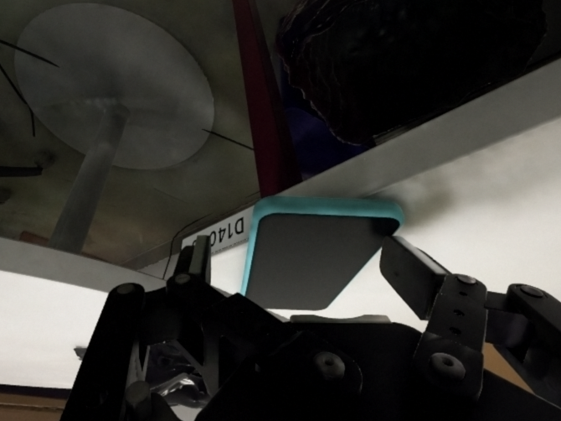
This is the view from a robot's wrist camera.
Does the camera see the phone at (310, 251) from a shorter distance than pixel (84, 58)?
yes

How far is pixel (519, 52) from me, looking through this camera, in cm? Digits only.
50.7

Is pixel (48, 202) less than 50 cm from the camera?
no

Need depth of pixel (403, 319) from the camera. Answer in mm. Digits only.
325

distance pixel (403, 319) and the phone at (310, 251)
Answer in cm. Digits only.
19.7

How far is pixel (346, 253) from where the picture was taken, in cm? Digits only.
17.9

